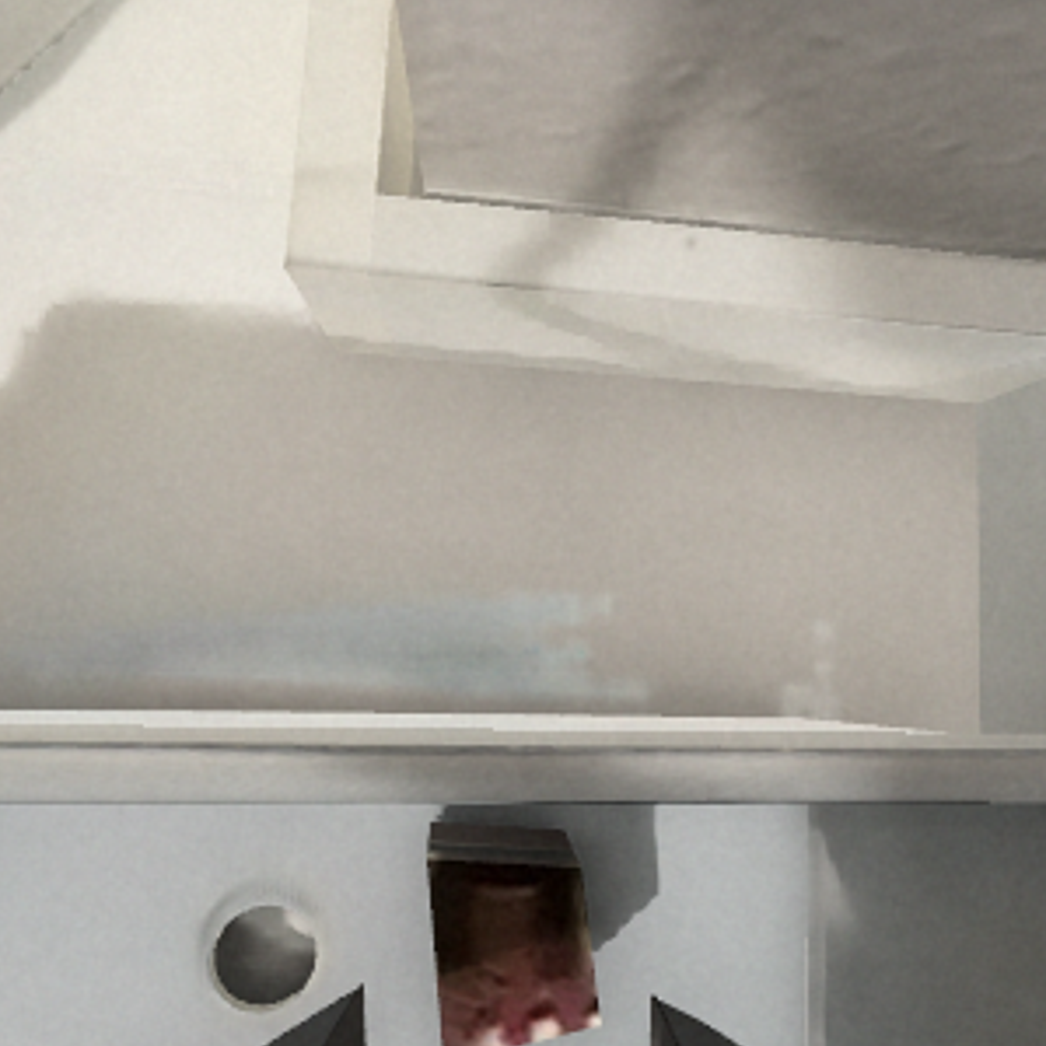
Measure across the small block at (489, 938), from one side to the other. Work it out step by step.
True size ≈ 2.9 cm
Opposite edges: (434, 943), (590, 930)
Size in the image = sqrt((590 - 434)^2 + (943 - 930)^2) = 157 px
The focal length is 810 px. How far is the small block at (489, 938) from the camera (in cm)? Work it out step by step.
Depth = focal length * true size / size in the image = 810 * 2.9 / 157 = 15.0 cm
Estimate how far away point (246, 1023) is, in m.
0.17
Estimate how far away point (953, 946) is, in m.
0.14
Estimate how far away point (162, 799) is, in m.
0.08
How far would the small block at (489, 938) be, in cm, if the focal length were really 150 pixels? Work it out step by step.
Depth = focal length * true size / size in the image = 150 * 2.9 / 157 = 2.8 cm
